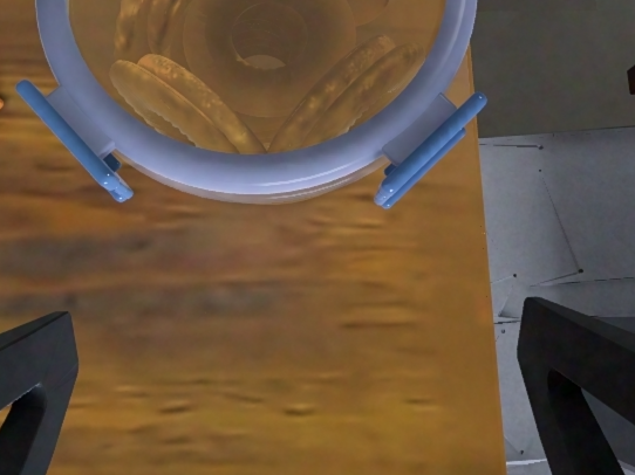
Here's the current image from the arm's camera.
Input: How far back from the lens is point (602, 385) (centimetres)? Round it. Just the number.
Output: 9
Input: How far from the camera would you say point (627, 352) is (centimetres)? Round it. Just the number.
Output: 8
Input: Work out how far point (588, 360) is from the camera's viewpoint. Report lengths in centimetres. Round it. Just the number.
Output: 9
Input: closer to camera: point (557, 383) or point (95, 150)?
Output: point (557, 383)
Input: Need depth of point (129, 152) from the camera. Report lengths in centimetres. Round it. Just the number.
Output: 15
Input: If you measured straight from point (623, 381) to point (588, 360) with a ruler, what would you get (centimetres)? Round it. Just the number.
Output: 1
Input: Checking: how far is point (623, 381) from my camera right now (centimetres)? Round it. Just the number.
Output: 9
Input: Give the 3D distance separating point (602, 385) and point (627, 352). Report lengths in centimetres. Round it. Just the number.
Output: 1
